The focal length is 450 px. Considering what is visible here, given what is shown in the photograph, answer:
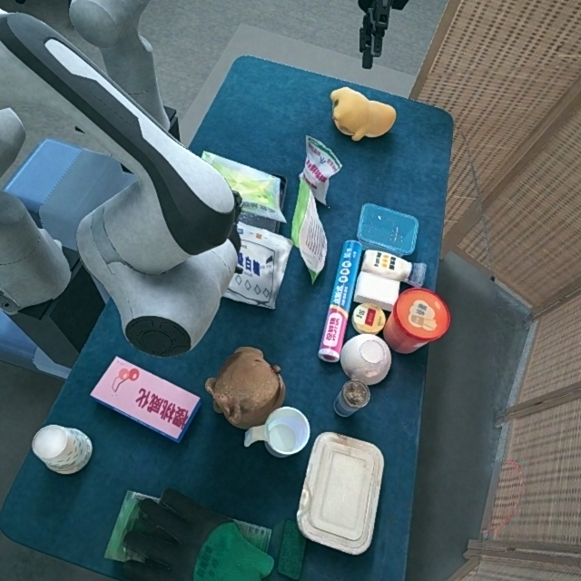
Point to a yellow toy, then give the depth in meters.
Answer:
(378, 122), 1.230 meters

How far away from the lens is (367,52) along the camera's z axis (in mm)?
1004

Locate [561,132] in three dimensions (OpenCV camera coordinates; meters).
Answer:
(0.849, -0.496, 1.413)

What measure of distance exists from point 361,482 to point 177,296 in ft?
1.72

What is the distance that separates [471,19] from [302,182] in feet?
2.51

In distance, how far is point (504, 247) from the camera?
5.993 ft

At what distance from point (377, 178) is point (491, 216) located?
781 mm

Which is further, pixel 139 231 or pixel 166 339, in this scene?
pixel 166 339

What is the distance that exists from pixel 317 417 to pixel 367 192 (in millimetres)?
613

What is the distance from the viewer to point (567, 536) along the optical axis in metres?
1.16

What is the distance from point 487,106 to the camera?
4.716ft

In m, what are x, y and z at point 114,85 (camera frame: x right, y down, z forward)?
(-0.161, -0.187, 0.412)

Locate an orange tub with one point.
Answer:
(399, 342)

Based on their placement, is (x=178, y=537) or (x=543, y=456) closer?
(x=178, y=537)

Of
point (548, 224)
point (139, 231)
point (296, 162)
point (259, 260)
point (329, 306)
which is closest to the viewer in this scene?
point (139, 231)

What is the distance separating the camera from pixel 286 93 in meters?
1.34

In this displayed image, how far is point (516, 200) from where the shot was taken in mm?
1661

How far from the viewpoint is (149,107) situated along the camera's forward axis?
1.10 m

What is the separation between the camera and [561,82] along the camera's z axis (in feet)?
4.29
